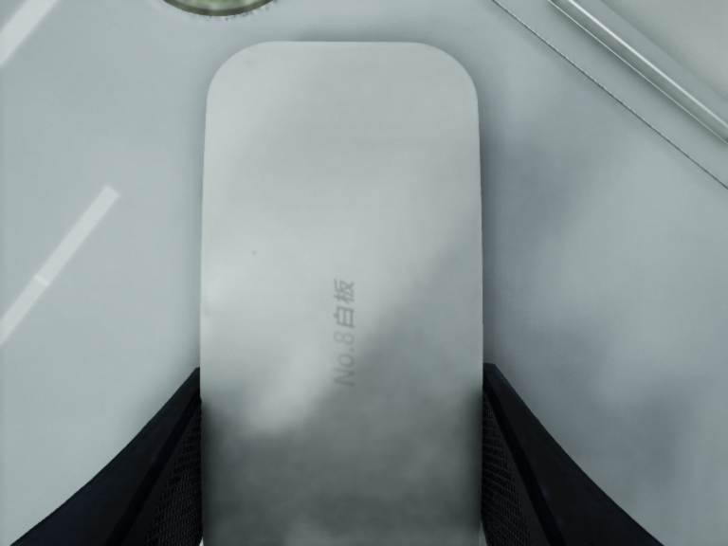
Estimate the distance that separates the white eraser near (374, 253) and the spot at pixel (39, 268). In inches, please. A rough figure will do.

Approx. 4 in.

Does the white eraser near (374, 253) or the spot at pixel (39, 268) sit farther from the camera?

The spot at pixel (39, 268).

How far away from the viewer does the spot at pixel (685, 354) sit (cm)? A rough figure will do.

Approx. 13 cm.

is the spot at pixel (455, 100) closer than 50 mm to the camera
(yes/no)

No.

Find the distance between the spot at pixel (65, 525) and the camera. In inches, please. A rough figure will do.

Approx. 3 in.

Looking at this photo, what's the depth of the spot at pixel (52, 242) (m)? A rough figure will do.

Approx. 0.13 m.

